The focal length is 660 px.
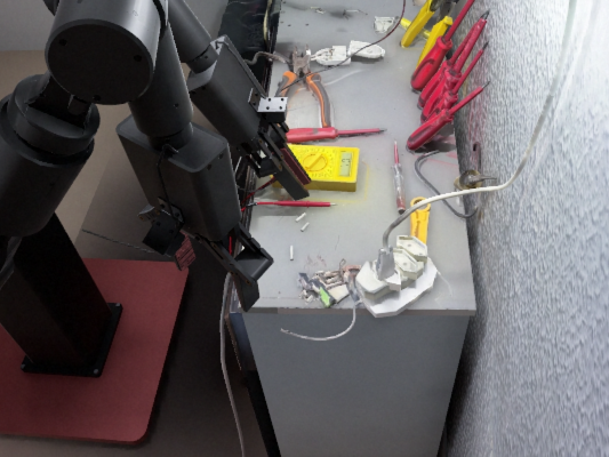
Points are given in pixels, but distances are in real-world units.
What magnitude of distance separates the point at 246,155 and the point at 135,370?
85.2 centimetres

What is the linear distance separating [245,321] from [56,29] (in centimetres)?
57.5

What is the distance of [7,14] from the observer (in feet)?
7.492

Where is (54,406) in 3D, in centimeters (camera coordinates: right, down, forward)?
(-55.6, 39.5, 146.1)

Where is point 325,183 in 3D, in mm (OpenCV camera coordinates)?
(29, -65, 942)

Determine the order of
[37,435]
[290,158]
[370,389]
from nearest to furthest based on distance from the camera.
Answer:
[290,158], [370,389], [37,435]

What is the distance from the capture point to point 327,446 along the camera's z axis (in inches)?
47.70

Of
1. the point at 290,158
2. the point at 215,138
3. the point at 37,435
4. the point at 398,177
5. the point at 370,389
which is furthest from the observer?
the point at 37,435

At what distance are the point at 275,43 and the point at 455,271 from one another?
57.1cm

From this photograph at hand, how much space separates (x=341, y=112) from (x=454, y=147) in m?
0.192

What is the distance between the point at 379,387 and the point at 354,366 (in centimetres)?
7.9

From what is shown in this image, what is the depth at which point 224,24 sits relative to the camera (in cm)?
181.7

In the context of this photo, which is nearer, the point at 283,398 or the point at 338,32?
the point at 283,398

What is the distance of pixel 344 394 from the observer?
103.6 centimetres

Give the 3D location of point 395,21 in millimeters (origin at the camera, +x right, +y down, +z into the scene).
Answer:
(167, -380, 1207)

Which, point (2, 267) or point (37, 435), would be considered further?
point (37, 435)

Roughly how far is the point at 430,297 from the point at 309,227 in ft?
0.640

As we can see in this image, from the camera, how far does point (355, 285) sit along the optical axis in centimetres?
83.2

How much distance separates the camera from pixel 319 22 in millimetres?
1222

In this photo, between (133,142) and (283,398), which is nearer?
(133,142)

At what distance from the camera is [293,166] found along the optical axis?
89.6 cm

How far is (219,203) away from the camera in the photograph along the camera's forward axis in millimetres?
556

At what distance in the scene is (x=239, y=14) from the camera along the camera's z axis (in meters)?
1.846
